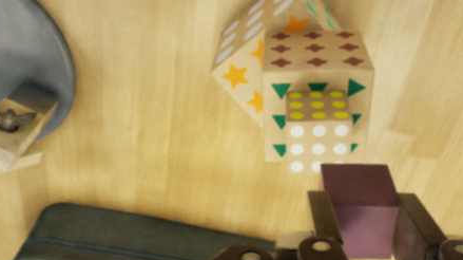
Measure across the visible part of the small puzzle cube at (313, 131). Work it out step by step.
Physical span ≈ 2.9 cm
Endpoints: (285, 132), (352, 131)
Span in pixels = √((352 - 285)² + (132 - 131)²) = 67 px
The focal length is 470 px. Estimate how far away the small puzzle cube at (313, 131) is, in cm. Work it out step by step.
Distance from the camera = focal length · physical span / span in pixels = 470 · 2.9 / 67 = 20.3 cm
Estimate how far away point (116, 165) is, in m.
0.421
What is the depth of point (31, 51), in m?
0.351
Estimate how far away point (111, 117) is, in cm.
39.2
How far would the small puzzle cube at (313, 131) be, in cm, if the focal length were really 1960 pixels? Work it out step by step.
Distance from the camera = focal length · physical span / span in pixels = 1960 · 2.9 / 67 = 84.8 cm
